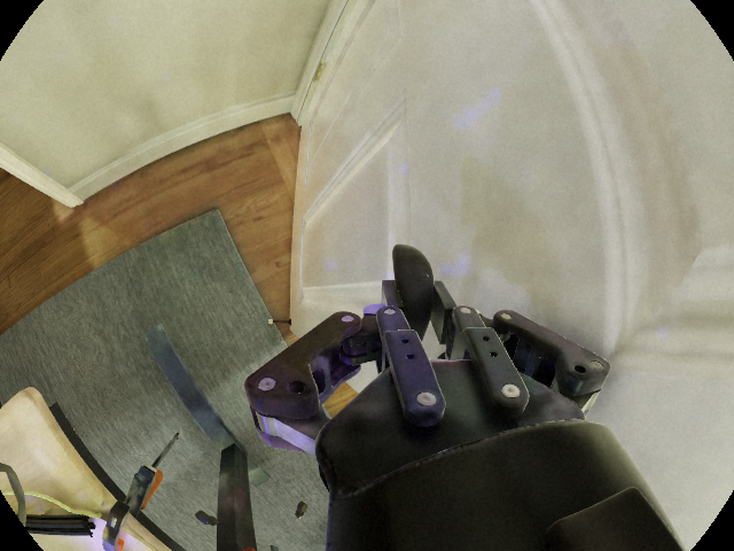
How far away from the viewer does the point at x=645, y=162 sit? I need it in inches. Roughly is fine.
About 3 inches.
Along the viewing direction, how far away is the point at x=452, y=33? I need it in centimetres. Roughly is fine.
It's roughly 19 centimetres from the lens.
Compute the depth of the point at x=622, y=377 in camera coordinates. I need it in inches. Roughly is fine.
Close to 3 inches.
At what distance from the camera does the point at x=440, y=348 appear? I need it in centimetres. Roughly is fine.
Close to 21 centimetres.
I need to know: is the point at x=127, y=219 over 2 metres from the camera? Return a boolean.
False
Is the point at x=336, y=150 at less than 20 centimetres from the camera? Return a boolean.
False
